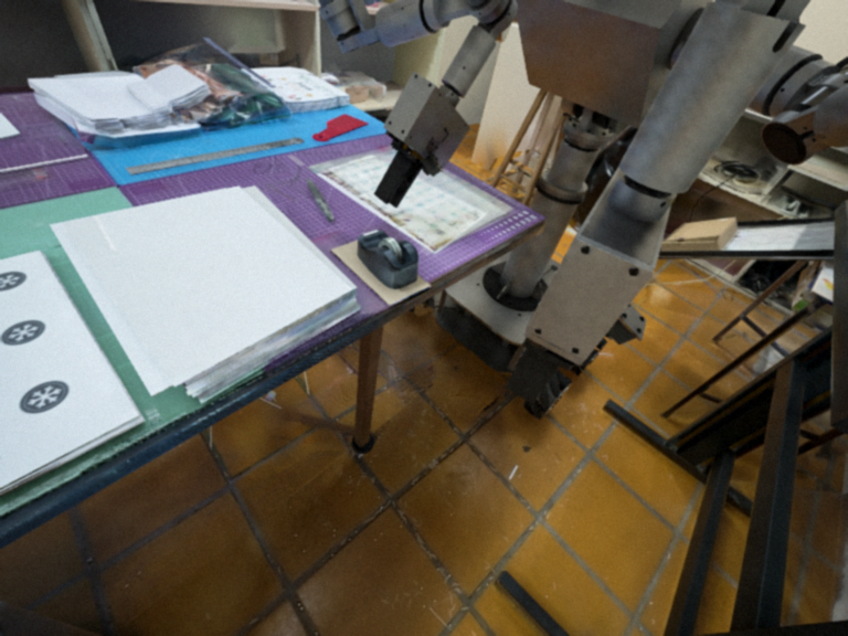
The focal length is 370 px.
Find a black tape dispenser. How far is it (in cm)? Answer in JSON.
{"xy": [384, 255], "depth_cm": 49.7}
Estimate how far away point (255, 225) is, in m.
0.505
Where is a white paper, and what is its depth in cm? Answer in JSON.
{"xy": [232, 277], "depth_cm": 43.0}
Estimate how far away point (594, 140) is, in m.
0.922
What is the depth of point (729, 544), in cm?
115.9
